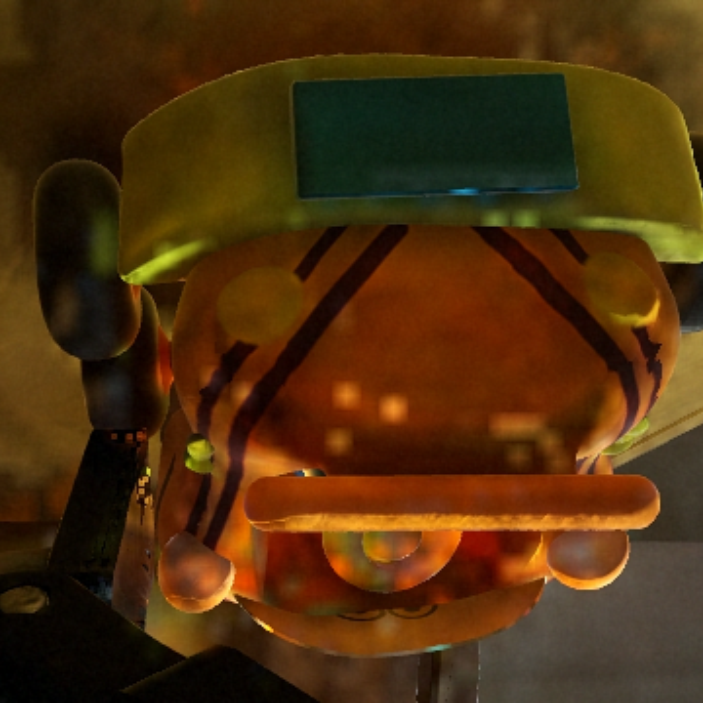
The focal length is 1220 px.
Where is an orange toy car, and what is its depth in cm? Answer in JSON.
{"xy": [385, 504], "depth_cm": 13.2}
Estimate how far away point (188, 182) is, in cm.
14.5
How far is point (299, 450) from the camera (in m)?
0.143
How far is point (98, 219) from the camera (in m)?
0.163
